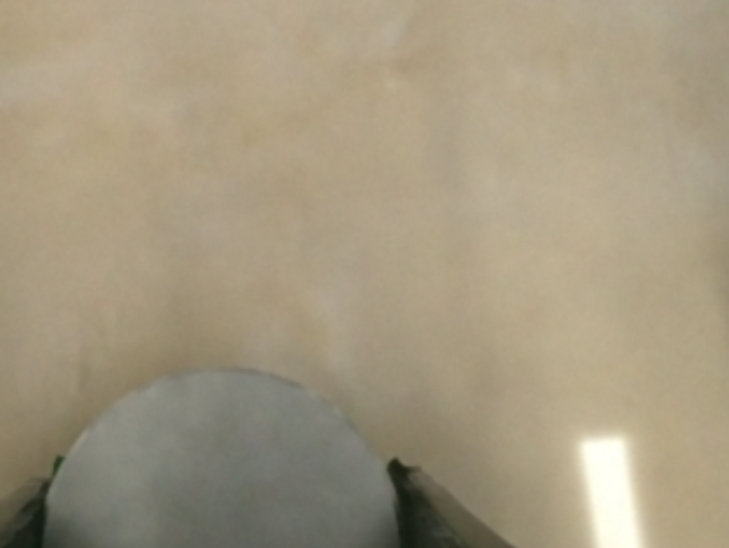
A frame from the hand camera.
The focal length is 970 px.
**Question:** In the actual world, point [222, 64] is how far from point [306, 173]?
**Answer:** 3.0 centimeters

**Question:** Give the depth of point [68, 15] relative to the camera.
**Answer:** 19.9 centimeters

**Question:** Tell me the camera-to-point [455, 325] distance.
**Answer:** 19.0 centimeters

